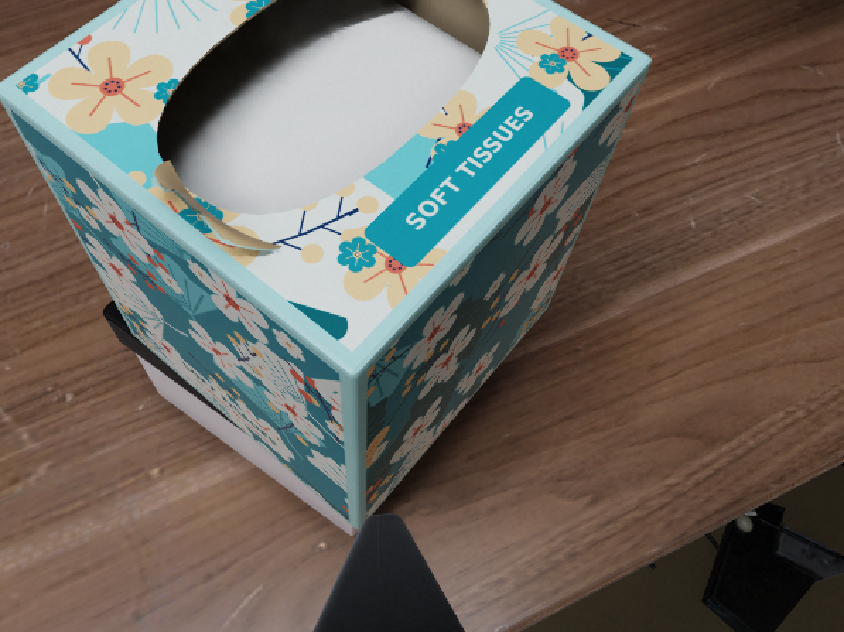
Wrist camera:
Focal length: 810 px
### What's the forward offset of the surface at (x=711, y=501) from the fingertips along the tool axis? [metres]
Still 0.195 metres.

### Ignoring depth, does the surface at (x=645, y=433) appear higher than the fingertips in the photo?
Yes.

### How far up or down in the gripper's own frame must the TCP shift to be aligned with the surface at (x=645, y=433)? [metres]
The up/down offset of the surface at (x=645, y=433) from the tool axis, in the gripper's frame, is 0.146 metres down.

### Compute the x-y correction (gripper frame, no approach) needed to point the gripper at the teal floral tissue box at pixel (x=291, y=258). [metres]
You'd move 0.017 metres to the left and 0.012 metres up.

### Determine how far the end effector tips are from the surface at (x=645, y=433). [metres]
0.293 metres, roughly.

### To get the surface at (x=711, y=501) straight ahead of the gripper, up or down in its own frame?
In the gripper's frame, pointing straight at the surface at (x=711, y=501) requires the gripper to move down.

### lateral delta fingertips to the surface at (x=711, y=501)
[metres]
It's 0.149 metres to the right.

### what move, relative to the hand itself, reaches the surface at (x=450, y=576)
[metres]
0.031 metres to the right, 0.180 metres down and 0.169 metres forward.

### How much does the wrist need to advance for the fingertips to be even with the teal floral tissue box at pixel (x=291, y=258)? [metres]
That'd be 0.071 metres.

